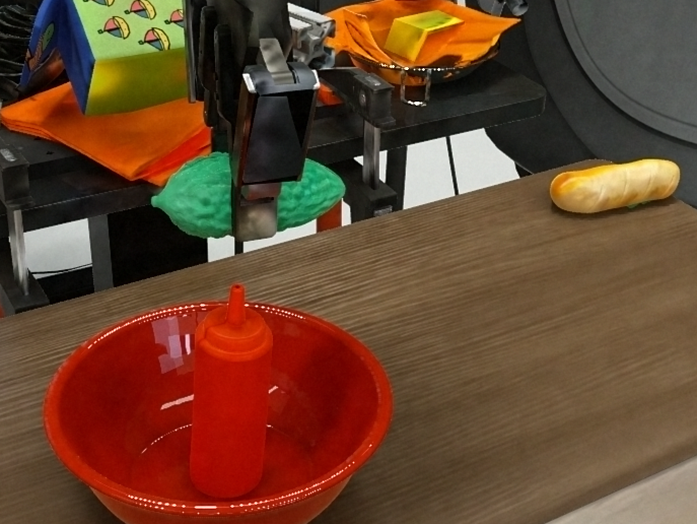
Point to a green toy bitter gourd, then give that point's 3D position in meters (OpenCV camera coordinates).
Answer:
(198, 197), at (-0.072, -0.031, 0.575)

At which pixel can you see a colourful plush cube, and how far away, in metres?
(91, 28), 0.775 metres

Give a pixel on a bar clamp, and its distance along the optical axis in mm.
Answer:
[26,291], 772 mm

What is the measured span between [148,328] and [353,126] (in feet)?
1.078

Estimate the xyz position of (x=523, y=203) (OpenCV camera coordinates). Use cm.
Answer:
(12.3, -4.1, 85.0)

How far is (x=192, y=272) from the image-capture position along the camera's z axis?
75.5 cm

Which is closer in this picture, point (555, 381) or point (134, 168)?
point (555, 381)

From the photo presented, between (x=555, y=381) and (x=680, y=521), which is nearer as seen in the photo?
(x=680, y=521)

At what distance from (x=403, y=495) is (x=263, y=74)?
217 millimetres

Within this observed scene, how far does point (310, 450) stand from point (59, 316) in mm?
194

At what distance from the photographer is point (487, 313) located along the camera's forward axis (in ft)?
2.383

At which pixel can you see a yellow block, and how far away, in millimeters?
(416, 31), 987 millimeters

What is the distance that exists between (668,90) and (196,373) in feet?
2.621

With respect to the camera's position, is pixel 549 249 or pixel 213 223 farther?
pixel 549 249

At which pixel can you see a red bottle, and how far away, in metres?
(225, 432), 0.547 metres

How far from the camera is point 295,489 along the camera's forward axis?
1.655 feet

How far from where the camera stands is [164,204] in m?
0.583

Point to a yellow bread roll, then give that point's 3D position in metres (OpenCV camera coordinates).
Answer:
[589,198], at (0.167, -0.044, 0.830)

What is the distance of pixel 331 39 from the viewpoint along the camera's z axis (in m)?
0.991

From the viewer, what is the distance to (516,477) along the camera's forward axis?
59.9 centimetres

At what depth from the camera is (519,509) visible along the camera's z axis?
22.80 inches

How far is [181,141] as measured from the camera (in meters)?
0.813

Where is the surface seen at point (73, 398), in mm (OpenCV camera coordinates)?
(-129, 64, 569)
